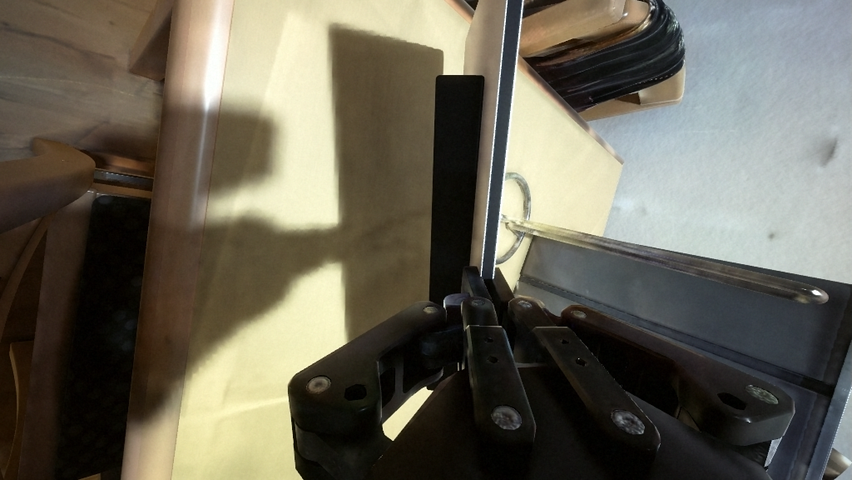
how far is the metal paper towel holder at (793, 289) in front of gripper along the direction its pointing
8.8 centimeters

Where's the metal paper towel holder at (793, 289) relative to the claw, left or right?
Right

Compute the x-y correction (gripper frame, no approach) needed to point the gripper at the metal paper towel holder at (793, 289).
27.8 centimeters to the right, 4.9 centimeters down

